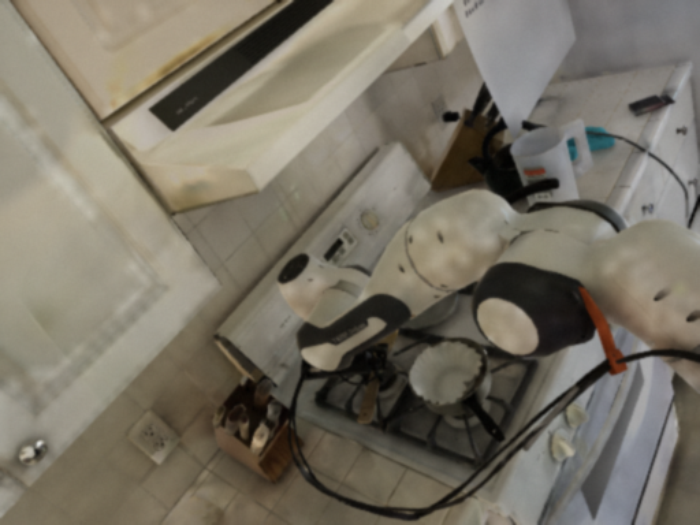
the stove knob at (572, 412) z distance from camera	99.5 cm
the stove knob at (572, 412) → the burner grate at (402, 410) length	32.9 cm
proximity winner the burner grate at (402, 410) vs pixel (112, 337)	pixel (112, 337)
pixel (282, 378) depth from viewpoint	118.1 cm
